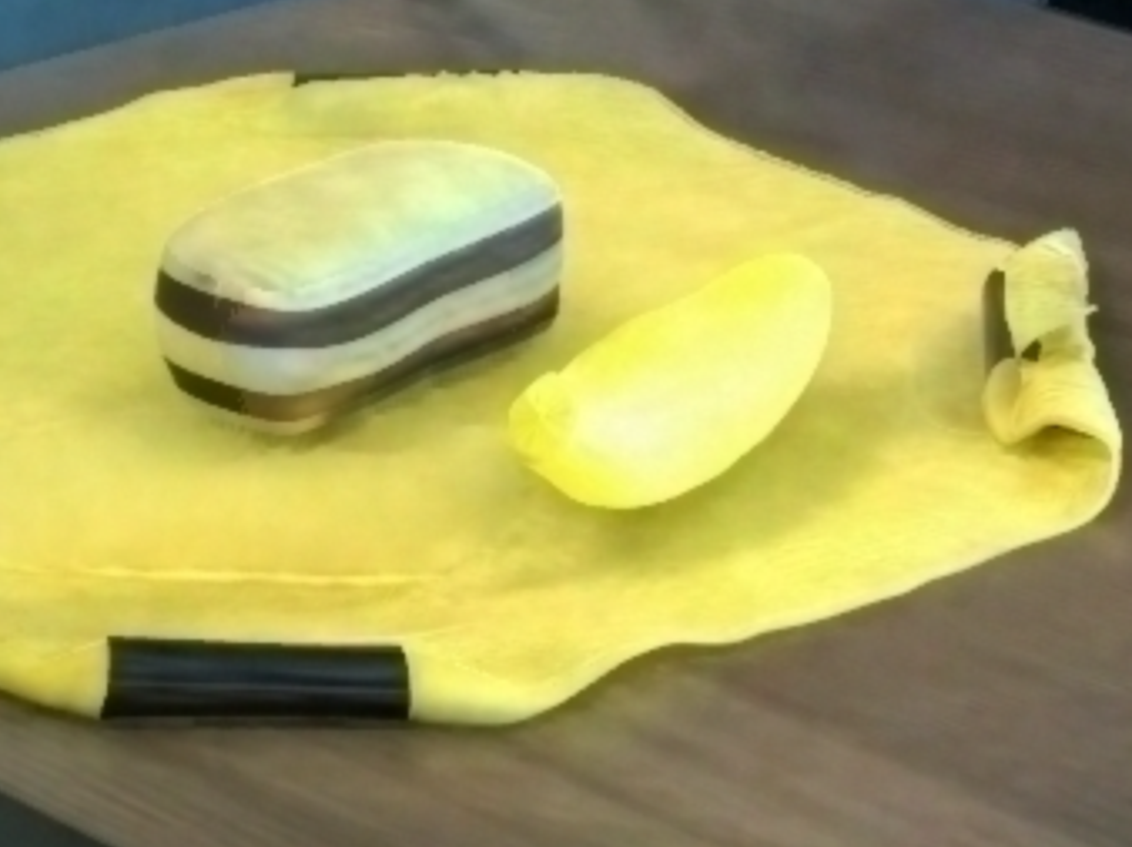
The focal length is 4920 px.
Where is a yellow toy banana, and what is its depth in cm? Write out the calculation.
Pixel: (601, 433)
Edges: (639, 317), (733, 463)
Size in pixels = √((733 - 639)² + (463 - 317)²) = 174 px
True size ≈ 3.1 cm
Distance = focal length · true size / size in pixels = 4920 · 3.1 / 174 = 87.7 cm
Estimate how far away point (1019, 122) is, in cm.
110.8
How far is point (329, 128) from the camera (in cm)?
108.2
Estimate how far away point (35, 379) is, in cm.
94.2
